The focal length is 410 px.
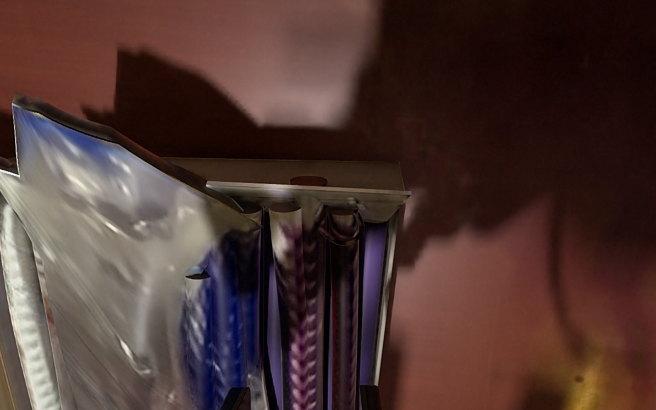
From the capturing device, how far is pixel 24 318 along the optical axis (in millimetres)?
194

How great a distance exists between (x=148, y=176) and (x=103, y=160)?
0.64 inches

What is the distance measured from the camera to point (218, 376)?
19.2 cm

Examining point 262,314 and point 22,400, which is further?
point 22,400

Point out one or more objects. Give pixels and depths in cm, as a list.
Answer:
- spiral coils [307,280]: 17.4 cm
- clear plastic bag [87,210]: 16.4 cm

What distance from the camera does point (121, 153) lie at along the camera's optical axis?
0.15 meters

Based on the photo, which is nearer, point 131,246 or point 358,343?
point 131,246

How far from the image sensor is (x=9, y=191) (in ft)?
0.56

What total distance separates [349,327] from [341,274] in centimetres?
2.7

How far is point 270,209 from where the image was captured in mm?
162

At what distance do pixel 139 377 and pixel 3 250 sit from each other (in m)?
0.08

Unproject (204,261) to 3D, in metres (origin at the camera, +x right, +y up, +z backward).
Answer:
(-0.052, -0.024, -0.173)

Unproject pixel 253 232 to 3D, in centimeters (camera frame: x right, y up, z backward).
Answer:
(-3.1, -1.1, -16.9)

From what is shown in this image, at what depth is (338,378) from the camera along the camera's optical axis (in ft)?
0.63

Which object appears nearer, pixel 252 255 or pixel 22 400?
pixel 252 255

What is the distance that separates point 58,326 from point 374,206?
15.4 centimetres

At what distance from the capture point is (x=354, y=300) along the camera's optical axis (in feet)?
0.59

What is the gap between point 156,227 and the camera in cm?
16.2
